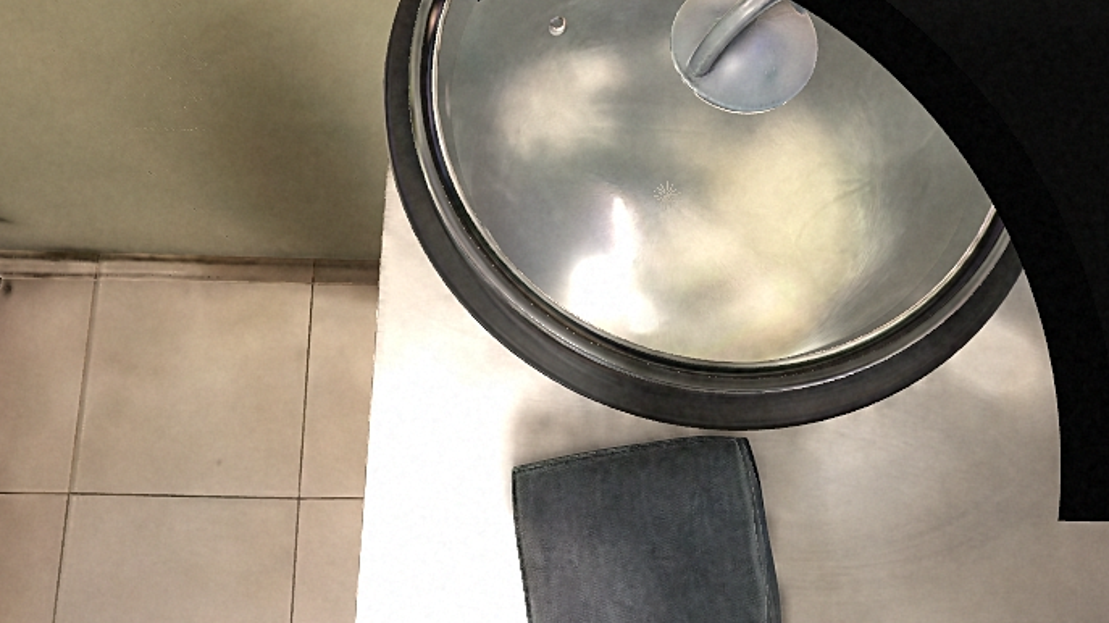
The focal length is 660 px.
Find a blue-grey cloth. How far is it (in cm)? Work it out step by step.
Position in the image: (694, 570)
Edge pixels: (523, 593), (773, 556)
Apparent size = √((773 - 523)² + (593 - 556)²) = 253 px
Real size ≈ 14.7 cm
Depth = focal length × real size / apparent size = 660 × 14.7 / 253 = 38.3 cm
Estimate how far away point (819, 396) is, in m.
0.287
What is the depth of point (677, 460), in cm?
39.0
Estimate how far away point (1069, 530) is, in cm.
39.6
